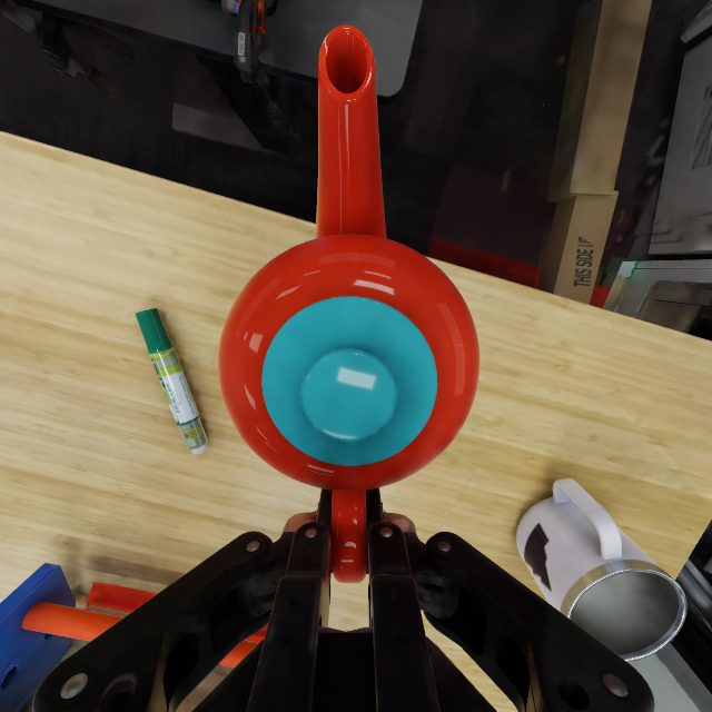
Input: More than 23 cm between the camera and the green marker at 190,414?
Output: yes
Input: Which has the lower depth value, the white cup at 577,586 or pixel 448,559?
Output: pixel 448,559
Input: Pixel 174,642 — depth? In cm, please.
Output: 8.8
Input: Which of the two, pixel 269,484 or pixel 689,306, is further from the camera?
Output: pixel 689,306
